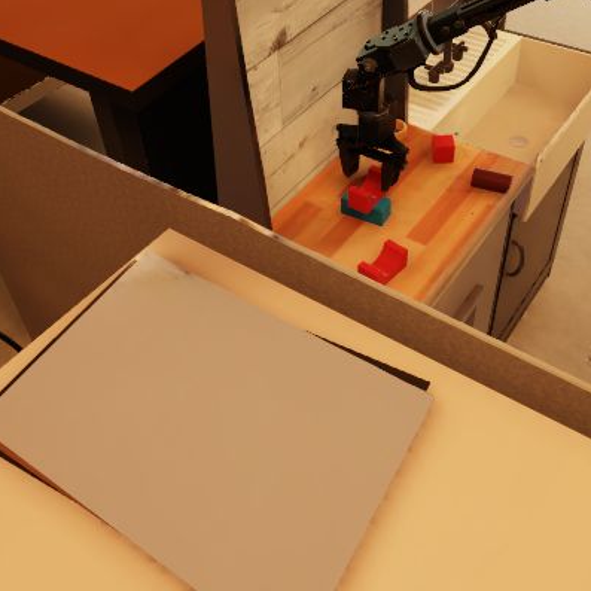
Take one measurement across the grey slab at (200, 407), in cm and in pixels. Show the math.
True size ≈ 21.3 cm
Endpoints: (131, 541), (254, 305)
Size in pixels = √((254 − 131)² + (541 − 305)²) = 266 px
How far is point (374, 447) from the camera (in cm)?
53.1
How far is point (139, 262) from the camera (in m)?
0.681
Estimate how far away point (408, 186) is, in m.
1.020
